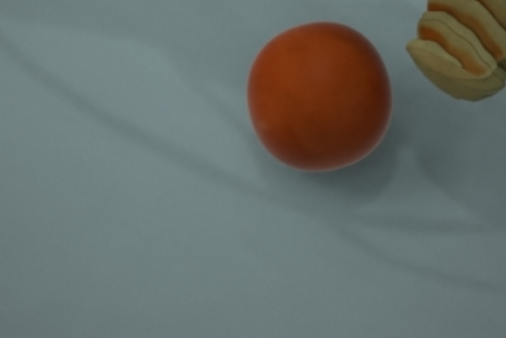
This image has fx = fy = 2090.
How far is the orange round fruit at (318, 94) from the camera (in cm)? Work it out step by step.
Physical size ≈ 7.5 cm
Edge pixels: (301, 24), (337, 168)
Size in the image = √((337 - 301)² + (168 - 24)²) = 148 px
Distance from the camera = focal length × physical size / size in the image = 2090 × 7.5 / 148 = 105.9 cm
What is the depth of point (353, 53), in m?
1.046
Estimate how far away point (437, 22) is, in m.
1.020
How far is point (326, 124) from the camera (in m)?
1.038
